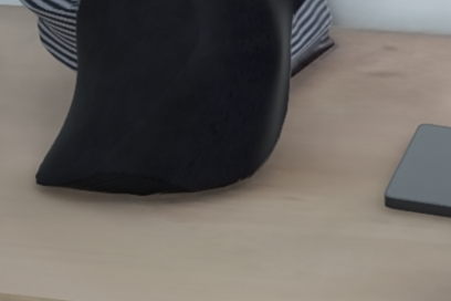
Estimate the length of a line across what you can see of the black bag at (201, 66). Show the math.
Real size ≈ 15.8 cm
Opposite edges: (76, 47), (290, 81)
Size in pixels = √((290 - 76)² + (81 - 47)²) = 217 px
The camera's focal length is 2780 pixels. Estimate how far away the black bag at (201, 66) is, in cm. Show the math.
Distance from the camera = focal length · real size / size in pixels = 2780 · 15.8 / 217 = 202.4 cm
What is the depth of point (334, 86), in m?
2.15
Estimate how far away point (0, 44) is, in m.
2.26
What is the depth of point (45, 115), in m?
2.09
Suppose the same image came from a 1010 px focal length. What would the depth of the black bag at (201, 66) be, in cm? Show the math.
Distance from the camera = focal length · real size / size in pixels = 1010 · 15.8 / 217 = 73.5 cm
